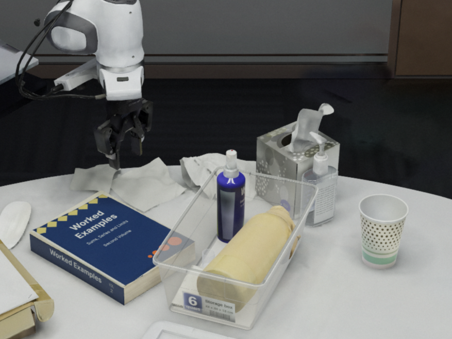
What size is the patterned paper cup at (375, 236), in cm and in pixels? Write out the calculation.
Actual size ~ 13.2 cm
Edges: (368, 265), (387, 194)
Size in pixels = sqrt((387 - 368)**2 + (265 - 194)**2) = 73 px
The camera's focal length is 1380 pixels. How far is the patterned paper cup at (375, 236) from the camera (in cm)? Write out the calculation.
Distance = focal length * actual size / size in pixels = 1380 * 13.2 / 73 = 249.5 cm
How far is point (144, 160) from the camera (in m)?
4.153
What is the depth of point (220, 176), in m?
2.468
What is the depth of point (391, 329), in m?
2.314
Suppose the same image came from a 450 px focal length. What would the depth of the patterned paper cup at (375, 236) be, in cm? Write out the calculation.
Distance = focal length * actual size / size in pixels = 450 * 13.2 / 73 = 81.4 cm
